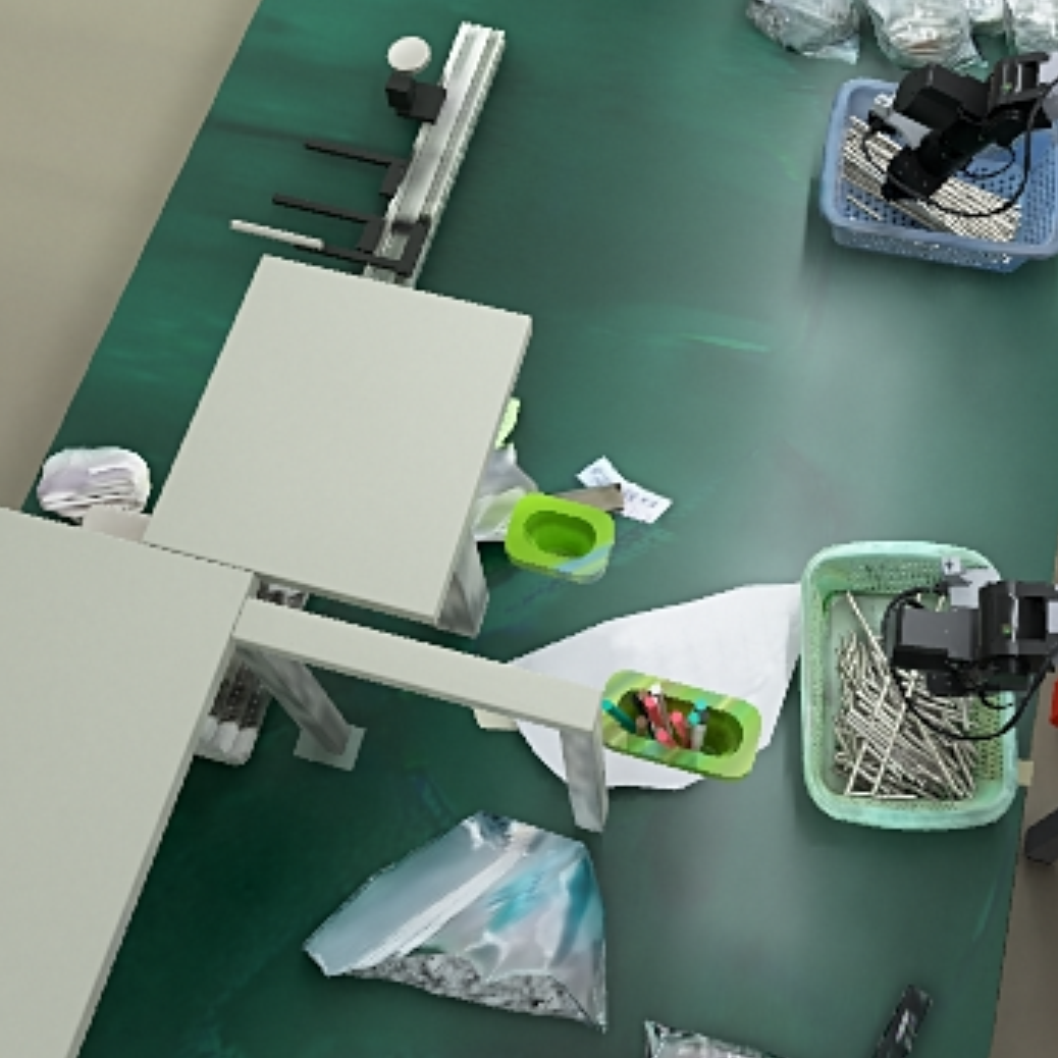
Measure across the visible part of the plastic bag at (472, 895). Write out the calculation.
True span ~ 18.5 cm
Edges: (452, 996), (490, 813)
Span in the image = sqrt((490 - 452)**2 + (996 - 813)**2) = 187 px
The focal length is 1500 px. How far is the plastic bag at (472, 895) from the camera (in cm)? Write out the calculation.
Distance from the camera = focal length * true span / span in the image = 1500 * 18.5 / 187 = 148.4 cm
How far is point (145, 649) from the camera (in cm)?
116.9
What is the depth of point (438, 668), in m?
1.16
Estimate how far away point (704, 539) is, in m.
1.76
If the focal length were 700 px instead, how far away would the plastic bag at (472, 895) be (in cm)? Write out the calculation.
Distance from the camera = focal length * true span / span in the image = 700 * 18.5 / 187 = 69.3 cm
